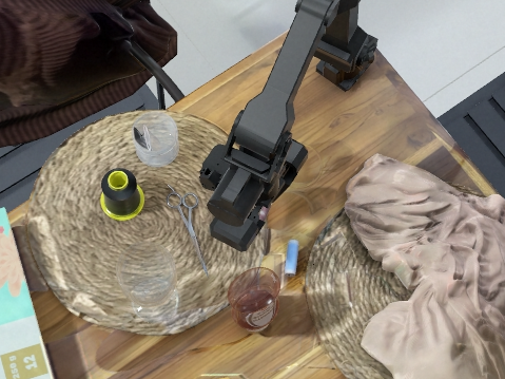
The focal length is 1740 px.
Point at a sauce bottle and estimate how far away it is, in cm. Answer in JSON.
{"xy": [253, 311], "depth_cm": 244.6}
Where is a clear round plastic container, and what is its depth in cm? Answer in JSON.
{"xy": [162, 157], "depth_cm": 263.2}
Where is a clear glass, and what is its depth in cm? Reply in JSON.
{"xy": [150, 302], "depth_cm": 243.4}
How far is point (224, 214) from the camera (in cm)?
238.2
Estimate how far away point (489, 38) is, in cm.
361.5
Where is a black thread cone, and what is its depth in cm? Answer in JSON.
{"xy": [130, 204], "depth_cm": 259.1}
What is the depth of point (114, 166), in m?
2.65
